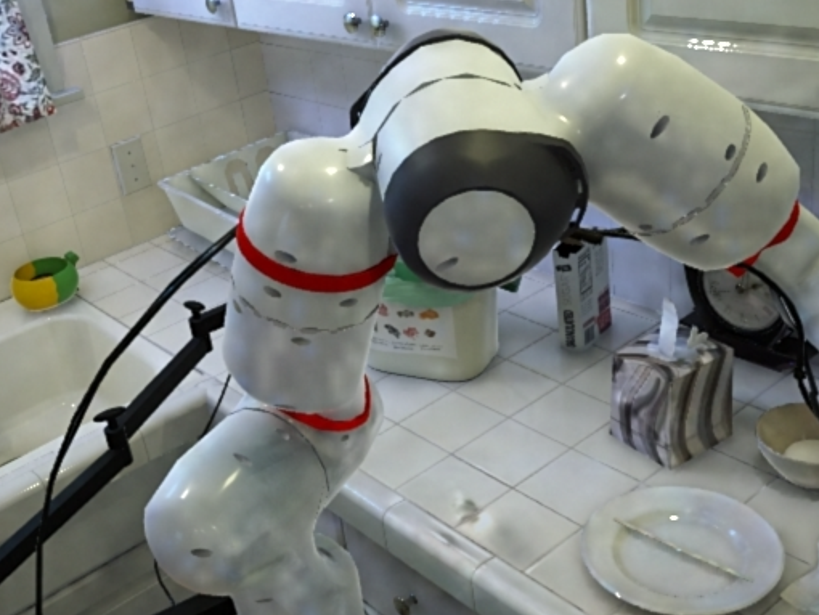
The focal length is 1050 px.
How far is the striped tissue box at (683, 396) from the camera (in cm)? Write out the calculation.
Actual size ~ 14.6 cm
Opposite edges: (611, 395), (731, 397)
Size in pixels = sqrt((731 - 611)**2 + (397 - 395)**2) = 120 px
Distance from the camera = focal length * actual size / size in pixels = 1050 * 14.6 / 120 = 127.8 cm
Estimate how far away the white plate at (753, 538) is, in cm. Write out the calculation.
Actual size ~ 21.0 cm
Opposite edges: (581, 551), (783, 551)
Size in pixels = 783 - 581 = 202 px
Distance from the camera = focal length * actual size / size in pixels = 1050 * 21.0 / 202 = 109.2 cm
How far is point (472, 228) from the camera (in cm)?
59.9
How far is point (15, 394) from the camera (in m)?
2.004
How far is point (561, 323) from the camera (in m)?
1.592
